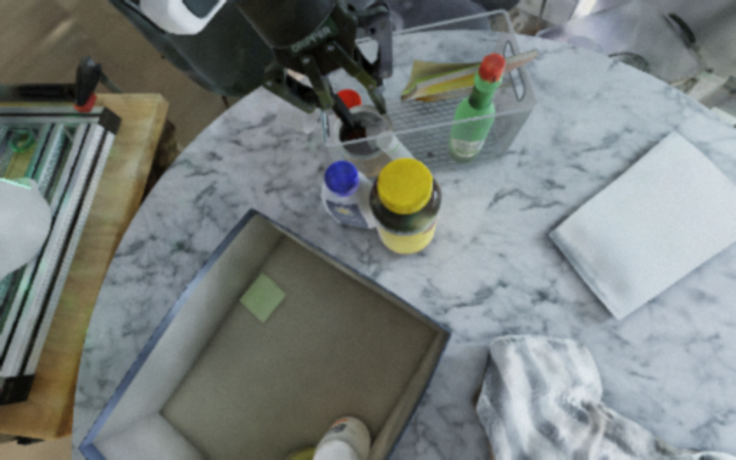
Operator: In this picture, how far from the camera is the spot at (230, 78)? Round it.
Robot: About 96cm.
Operator: Which is at less depth: the white folded sheet at (615, 243) or the book at (427, 79)?
Robot: The closer one is the book.
Operator: What distance is the spot at (130, 151) from the camera at? Round it.
Robot: I'd estimate 62cm.
Operator: So how far away from us is the box at (286, 365) in this picture? Round it.
Robot: 44cm, roughly.
Operator: Given the spot at (314, 97) and the spot at (460, 197), return the one farther from the camera.
Robot: The spot at (460, 197) is farther.
Operator: Work out how far the sticky note at (263, 305) is from the camera's viewpoint. Round it.
Robot: Estimated at 47cm.
Operator: For this image, determine the depth of the spot at (321, 266). Round it.
Robot: Maybe 48cm.
Operator: How much distance lies between the box at (286, 365) and the book at (427, 79), point to point? Round it.
Robot: It's about 40cm.
